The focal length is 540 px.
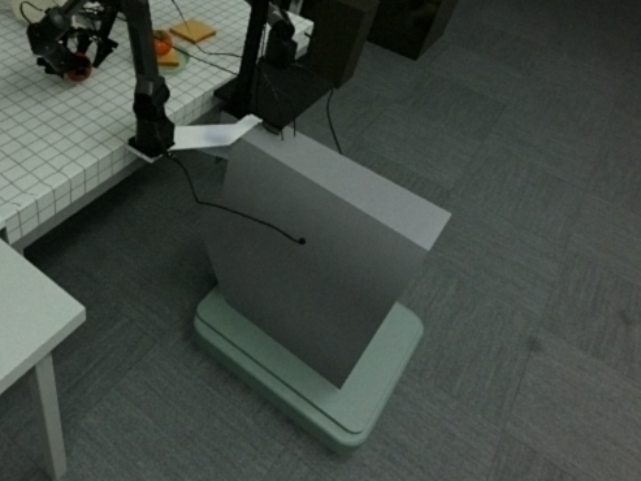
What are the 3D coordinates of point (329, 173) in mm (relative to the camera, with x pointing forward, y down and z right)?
(1449, -183, 11)

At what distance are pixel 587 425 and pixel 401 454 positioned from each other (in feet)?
2.144

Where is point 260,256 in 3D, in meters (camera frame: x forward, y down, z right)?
(1.561, 0.039, -0.183)

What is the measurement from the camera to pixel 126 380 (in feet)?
5.410

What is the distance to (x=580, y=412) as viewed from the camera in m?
2.098

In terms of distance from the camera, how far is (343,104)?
3.000 m

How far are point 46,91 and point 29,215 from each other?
43.3 cm

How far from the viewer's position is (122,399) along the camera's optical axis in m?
1.608

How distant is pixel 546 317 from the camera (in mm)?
2343

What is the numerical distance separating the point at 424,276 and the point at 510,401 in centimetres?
50.4

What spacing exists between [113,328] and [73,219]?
1.709 feet

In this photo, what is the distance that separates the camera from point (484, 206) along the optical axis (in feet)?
8.881

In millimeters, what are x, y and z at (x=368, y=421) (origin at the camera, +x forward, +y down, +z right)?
(1693, 500, 107)

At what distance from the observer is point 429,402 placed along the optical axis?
1.944 m

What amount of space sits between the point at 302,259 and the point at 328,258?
0.073m

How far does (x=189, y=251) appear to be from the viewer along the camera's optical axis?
80.39 inches

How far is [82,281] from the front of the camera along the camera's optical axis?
1813mm
